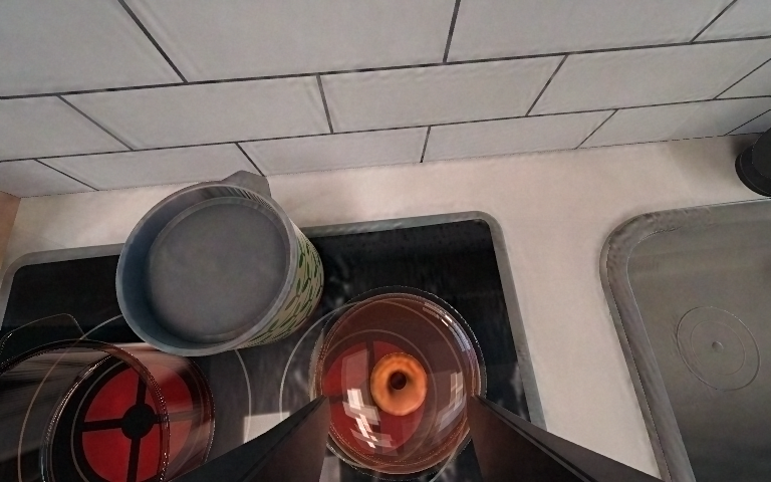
Need the left-right offset of the spot at pixel (220,448) wrt the fingertips. Answer in cm. Roughly is fine. -> left by 8
From the tips of the fingers, how far is it to the clear pot lid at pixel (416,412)? Answer in cm. Roughly is fine. Leave out the unit. -> 3
Check the distance from my fingertips to the spot at pixel (110,14). Answer in cm. Roughly is fine. Leave out the unit. -> 15
What distance is the spot at pixel (632,311) from the robot's fingertips? Answer in cm. Roughly is fine. Leave out the unit. -> 14
In the eye-in-hand camera, how far vertically is the spot at pixel (220,448) from the gripper's approach line? Answer in cm. Roughly is fine. -> down by 5
